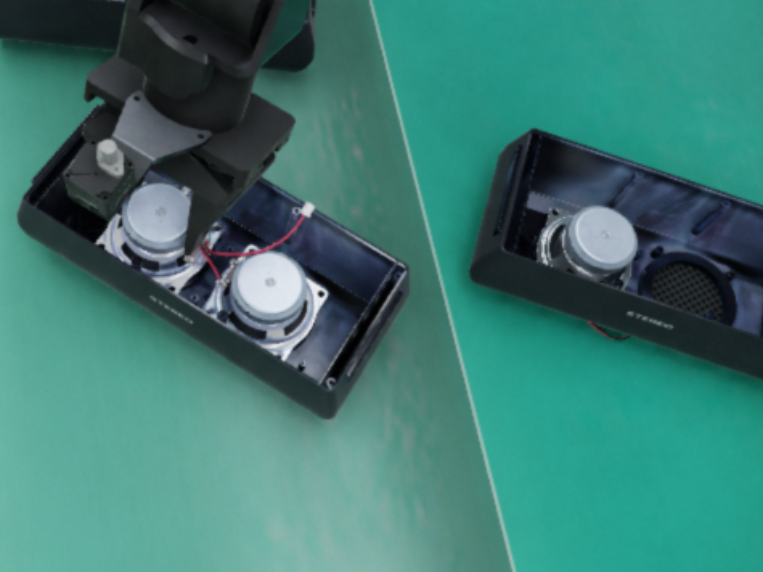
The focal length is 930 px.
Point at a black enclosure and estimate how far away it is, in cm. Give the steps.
Pixel: (707, 275)
Opposite edges: (637, 338), (690, 181)
Apparent size = √((690 − 637)² + (338 − 181)²) = 166 px
Physical size ≈ 10.9 cm
Distance = focal length × physical size / apparent size = 930 × 10.9 / 166 = 61.1 cm
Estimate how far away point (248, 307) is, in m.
0.56
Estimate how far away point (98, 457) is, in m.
0.56
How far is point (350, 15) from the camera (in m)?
0.70
